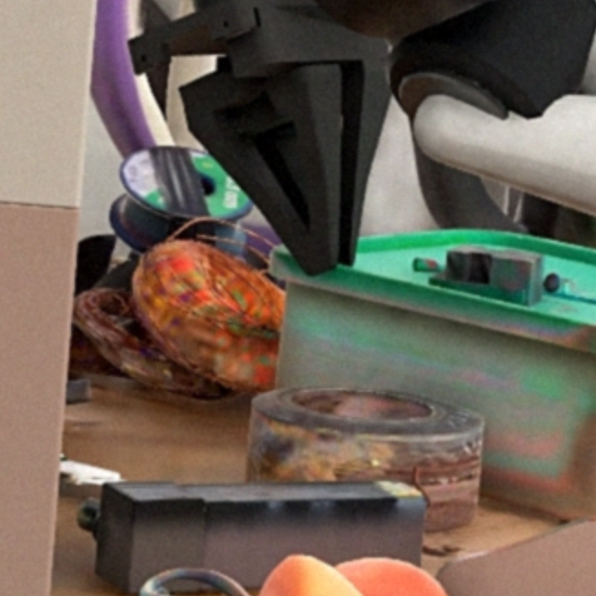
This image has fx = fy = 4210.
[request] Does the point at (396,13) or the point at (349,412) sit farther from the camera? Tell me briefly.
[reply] Probably the point at (349,412).
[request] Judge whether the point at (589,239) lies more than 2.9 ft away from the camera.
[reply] Yep.
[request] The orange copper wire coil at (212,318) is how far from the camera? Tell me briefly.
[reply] I'd say 5.5 ft.
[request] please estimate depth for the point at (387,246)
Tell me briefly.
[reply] Roughly 5.5 ft from the viewpoint.
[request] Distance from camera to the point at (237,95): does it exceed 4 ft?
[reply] Yep.
